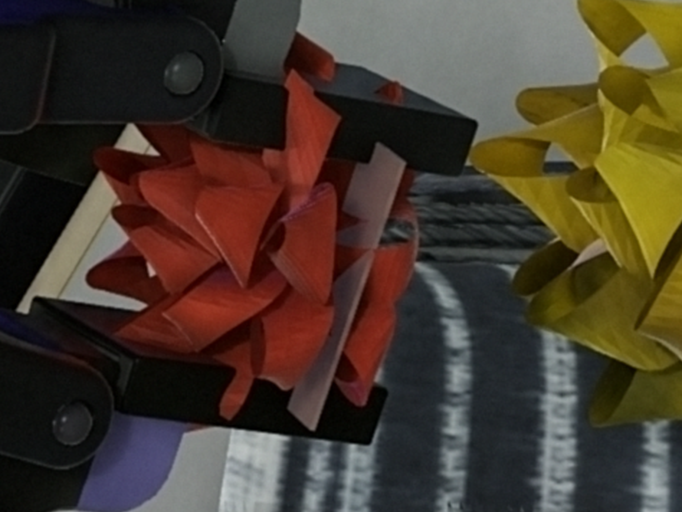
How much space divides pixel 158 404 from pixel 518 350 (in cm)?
15.3

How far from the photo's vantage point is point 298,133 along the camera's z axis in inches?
21.90

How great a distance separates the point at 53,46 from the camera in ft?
1.740

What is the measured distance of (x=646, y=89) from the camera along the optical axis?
64.7 cm

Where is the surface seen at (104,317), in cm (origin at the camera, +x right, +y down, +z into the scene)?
(-2.7, 0.7, 57.1)

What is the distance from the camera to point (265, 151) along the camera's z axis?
56.1 centimetres

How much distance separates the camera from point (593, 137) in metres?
0.653

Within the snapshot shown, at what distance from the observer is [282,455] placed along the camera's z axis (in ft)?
2.398

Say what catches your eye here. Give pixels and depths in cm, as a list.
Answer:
- red gift bow (252, 249): 55.6 cm
- yellow gift bow (671, 253): 64.2 cm

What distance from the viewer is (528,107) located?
0.673 metres

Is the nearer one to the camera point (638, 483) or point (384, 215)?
point (384, 215)

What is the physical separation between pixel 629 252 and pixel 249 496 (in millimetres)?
109

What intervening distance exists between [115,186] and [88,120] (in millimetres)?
41

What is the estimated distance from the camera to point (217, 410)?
0.565 m

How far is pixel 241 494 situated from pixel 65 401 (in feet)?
0.616

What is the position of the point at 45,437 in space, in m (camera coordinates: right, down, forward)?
(-0.032, 0.020, 0.547)
